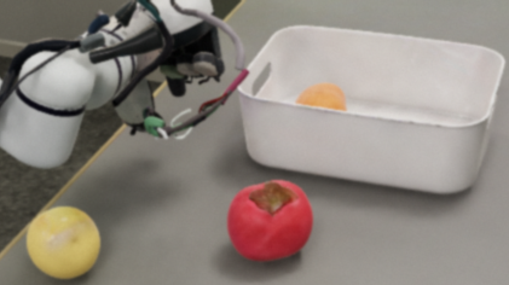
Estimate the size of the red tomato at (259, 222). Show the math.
Real span: about 8.4 cm
Edges: (227, 231), (311, 210)
Apparent span = sqrt((311 - 227)^2 + (231 - 210)^2) = 87 px
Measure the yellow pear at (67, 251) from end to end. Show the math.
Real span: about 6.9 cm
Edges: (47, 210), (79, 275)
Apparent span = sqrt((79 - 47)^2 + (275 - 210)^2) = 72 px
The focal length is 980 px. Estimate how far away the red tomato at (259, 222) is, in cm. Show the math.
Depth = focal length * real span / apparent span = 980 * 8.4 / 87 = 94.6 cm
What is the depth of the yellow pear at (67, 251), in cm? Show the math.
Depth = focal length * real span / apparent span = 980 * 6.9 / 72 = 93.9 cm
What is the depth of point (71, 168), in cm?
261.6
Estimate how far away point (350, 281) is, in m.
0.941
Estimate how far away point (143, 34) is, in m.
0.738
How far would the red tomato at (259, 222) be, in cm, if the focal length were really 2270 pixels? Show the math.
Depth = focal length * real span / apparent span = 2270 * 8.4 / 87 = 219.2 cm
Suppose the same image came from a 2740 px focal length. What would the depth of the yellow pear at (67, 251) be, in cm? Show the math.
Depth = focal length * real span / apparent span = 2740 * 6.9 / 72 = 262.6 cm
